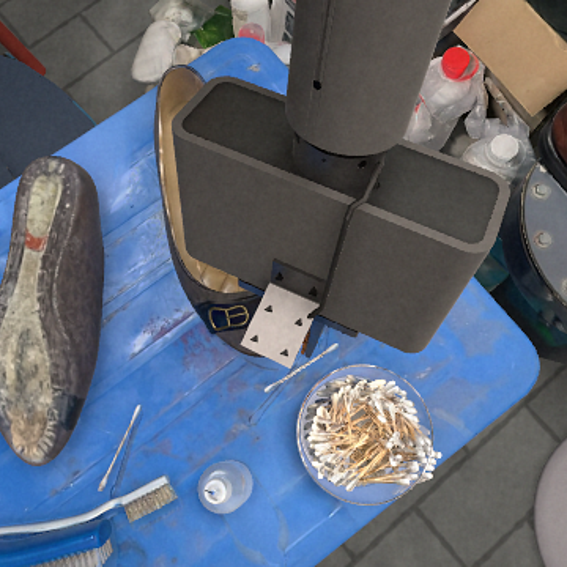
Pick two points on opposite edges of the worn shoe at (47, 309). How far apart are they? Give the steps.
Real span: about 22.9 cm
Edge pixels: (18, 457), (77, 164)
Span in pixels = sqrt((77 - 18)^2 + (457 - 164)^2) = 299 px
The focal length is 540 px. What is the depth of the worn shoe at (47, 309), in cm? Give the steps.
Distance from the camera = focal length * real span / span in pixels = 540 * 22.9 / 299 = 41.4 cm
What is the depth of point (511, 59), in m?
0.777
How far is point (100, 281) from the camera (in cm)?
44.7
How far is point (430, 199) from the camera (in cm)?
20.8
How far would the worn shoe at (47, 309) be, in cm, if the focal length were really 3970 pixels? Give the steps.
Distance from the camera = focal length * real span / span in pixels = 3970 * 22.9 / 299 = 304.1 cm
